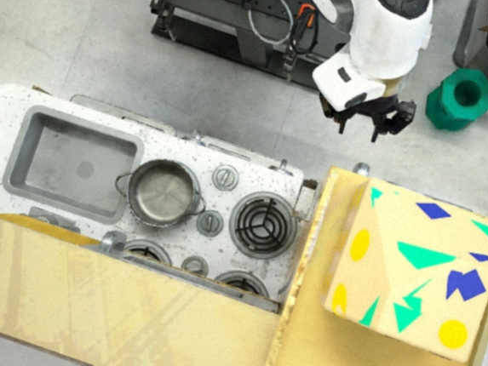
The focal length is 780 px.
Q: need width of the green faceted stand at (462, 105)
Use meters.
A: 0.13 m
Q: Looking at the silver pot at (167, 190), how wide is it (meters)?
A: 0.13 m
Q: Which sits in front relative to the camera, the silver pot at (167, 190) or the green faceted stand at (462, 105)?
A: The silver pot
